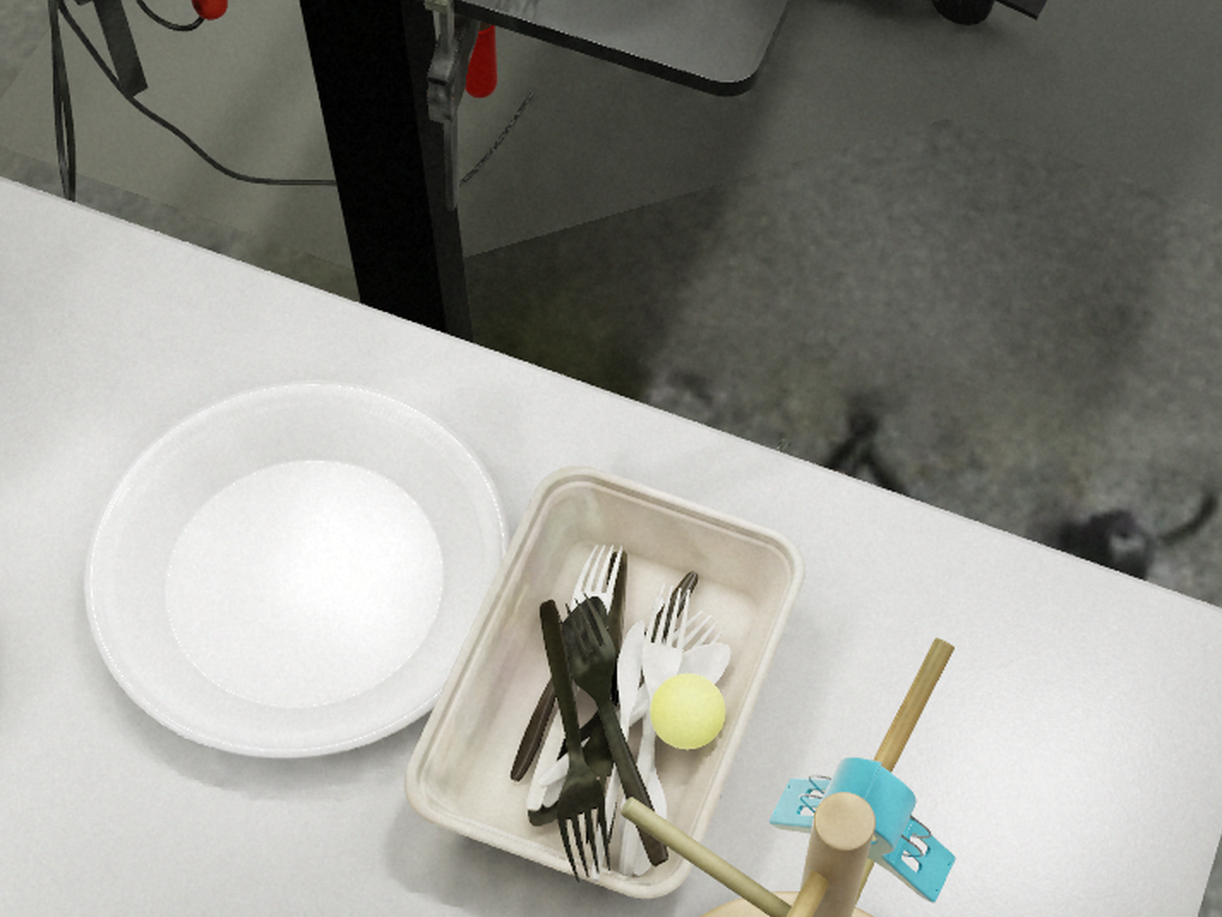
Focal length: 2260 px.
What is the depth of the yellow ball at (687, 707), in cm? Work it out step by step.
Real span ≈ 3.9 cm
Edges: (687, 673), (687, 748)
Span in the image = 748 - 673 = 75 px
Depth = focal length · real span / span in the image = 2260 · 3.9 / 75 = 117.5 cm
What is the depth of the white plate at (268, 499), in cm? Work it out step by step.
Real span ≈ 22.7 cm
Edges: (204, 745), (369, 387)
Span in the image = √((369 - 204)² + (745 - 387)²) = 394 px
Depth = focal length · real span / span in the image = 2260 · 22.7 / 394 = 130.2 cm
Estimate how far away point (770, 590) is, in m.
1.242
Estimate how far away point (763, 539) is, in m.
1.230
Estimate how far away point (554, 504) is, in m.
1.243
